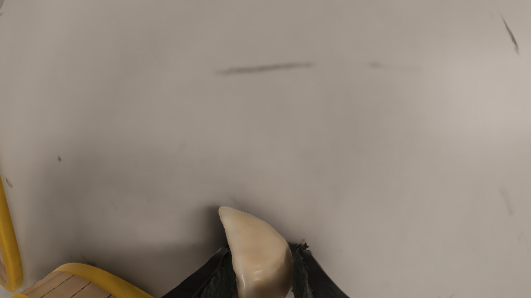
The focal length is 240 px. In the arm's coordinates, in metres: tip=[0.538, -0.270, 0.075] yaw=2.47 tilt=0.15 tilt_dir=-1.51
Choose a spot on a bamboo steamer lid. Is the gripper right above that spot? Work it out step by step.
Bamboo steamer lid: at (11, 227)
Going straight down, the gripper lands at: (265, 260)
Gap right in the image ≈ -0.260 m
Gap up in the image ≈ -0.027 m (measured in the arm's xy plane; from this camera angle, the point appears above the landing spot)
Image right, in the arm's axes = (cos(yaw), sin(yaw)) = (cos(2.47), sin(2.47)) = (-0.783, 0.622)
Image up, in the arm's axes = (-sin(yaw), cos(yaw)) = (-0.622, -0.783)
Move = gap right · image right + gap up · image up = -0.260 · (-0.783, 0.622) + (-0.027) · (-0.622, -0.783) = (0.220, -0.141) m
Goal = tip + move = (0.538, -0.270) + (0.220, -0.141) = (0.758, -0.411) m
Length of the move = √(0.220² + (-0.141)²) = 0.261 m
Lined up (within 0.02 m)? 0.261 ≥ 0.02, so no
